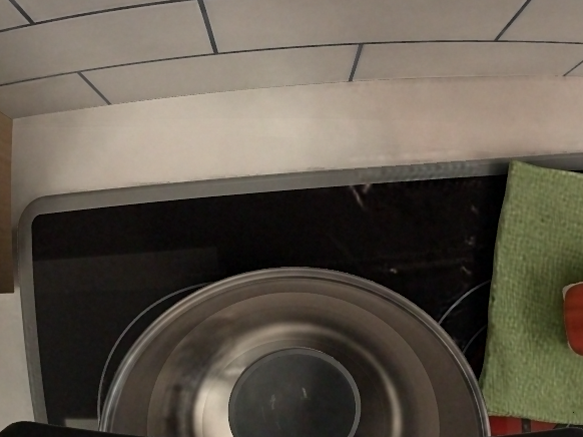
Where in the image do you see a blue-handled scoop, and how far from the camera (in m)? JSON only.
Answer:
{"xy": [268, 405], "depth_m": 0.149}

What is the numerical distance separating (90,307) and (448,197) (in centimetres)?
14.5

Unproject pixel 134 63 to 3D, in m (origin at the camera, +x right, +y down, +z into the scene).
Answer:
(-0.054, -0.053, 0.168)

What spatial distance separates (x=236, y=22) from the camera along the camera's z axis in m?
0.149

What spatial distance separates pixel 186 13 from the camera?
14.0 centimetres

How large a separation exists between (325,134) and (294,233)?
41 millimetres

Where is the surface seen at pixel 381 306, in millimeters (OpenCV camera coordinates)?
(28, 27, 159)

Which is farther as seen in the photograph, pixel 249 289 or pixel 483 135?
pixel 483 135

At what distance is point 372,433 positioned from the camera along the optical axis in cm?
18.5

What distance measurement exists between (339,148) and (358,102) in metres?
0.021

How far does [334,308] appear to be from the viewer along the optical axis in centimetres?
18.4

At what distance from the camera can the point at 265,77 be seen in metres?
0.195

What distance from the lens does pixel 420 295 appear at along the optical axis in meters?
0.192

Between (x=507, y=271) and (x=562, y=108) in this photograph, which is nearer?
(x=507, y=271)

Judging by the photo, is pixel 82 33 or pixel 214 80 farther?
pixel 214 80

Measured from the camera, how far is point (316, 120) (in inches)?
8.02

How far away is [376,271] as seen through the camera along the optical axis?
0.633 ft

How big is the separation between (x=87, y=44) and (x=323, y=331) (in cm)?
12.8
